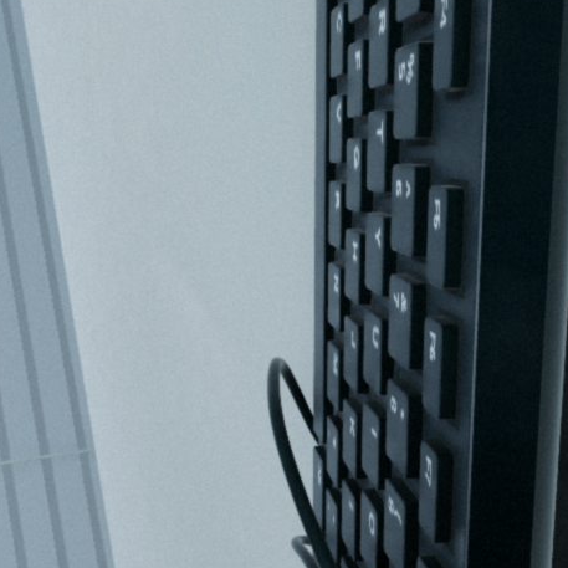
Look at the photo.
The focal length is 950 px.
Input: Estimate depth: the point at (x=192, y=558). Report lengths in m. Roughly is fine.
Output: Approximately 0.40 m
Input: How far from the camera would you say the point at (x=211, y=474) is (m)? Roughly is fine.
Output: Approximately 0.38 m
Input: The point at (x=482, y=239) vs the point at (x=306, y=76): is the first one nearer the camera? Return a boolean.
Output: True
